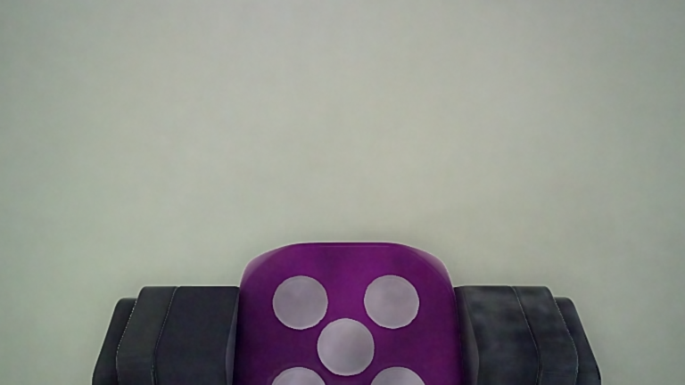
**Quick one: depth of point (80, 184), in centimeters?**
approx. 16.6 centimeters

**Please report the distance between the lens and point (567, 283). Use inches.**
approx. 5.7 inches

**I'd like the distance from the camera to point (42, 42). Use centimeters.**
approx. 18.9 centimeters

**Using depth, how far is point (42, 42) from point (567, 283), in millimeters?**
approx. 170 millimeters

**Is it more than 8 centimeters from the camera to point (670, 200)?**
yes

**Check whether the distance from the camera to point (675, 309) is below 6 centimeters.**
no

